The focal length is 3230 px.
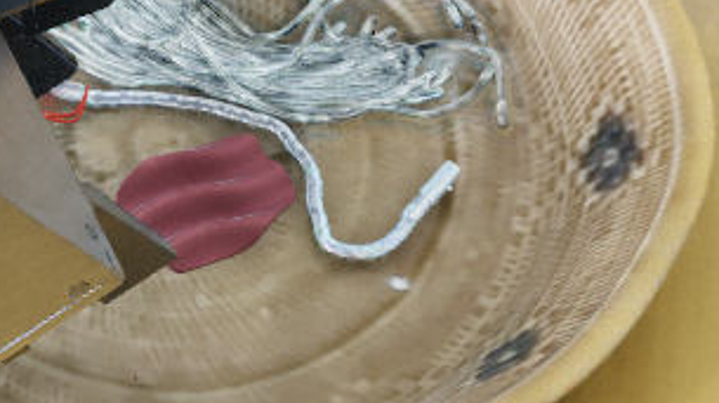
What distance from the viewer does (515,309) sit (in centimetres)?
94.2

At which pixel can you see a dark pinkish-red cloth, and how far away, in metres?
(218, 215), 0.961 metres

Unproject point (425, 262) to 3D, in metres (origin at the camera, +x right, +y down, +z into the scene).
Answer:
(0.020, 0.018, 0.958)

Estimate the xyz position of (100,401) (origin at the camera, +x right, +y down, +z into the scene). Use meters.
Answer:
(-0.074, 0.057, 0.923)

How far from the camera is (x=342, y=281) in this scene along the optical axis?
95.3cm

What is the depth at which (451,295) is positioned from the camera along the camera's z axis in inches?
37.47

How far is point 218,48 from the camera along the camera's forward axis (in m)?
0.991

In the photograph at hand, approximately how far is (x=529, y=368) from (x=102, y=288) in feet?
0.671

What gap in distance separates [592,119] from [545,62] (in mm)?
29

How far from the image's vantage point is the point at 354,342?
94.1cm

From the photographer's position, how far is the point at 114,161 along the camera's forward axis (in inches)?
38.17

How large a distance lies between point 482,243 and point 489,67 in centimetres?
6.1

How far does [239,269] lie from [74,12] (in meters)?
0.207

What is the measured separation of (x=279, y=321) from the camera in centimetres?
94.4

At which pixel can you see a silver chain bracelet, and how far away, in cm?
[196,107], 97.8 cm

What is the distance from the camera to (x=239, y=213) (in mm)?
963
